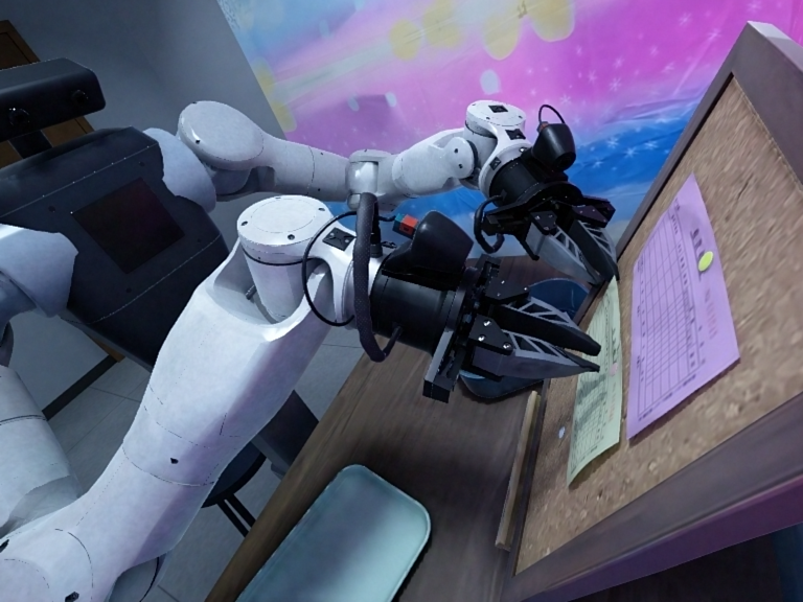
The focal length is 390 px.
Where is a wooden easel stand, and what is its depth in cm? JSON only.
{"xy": [511, 510], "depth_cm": 40.9}
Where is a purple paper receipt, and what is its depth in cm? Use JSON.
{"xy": [677, 332], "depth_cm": 20.8}
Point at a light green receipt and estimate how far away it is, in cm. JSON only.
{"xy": [591, 387], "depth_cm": 31.5}
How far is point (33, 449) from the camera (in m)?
0.33
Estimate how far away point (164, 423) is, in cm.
28.9
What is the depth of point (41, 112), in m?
0.38
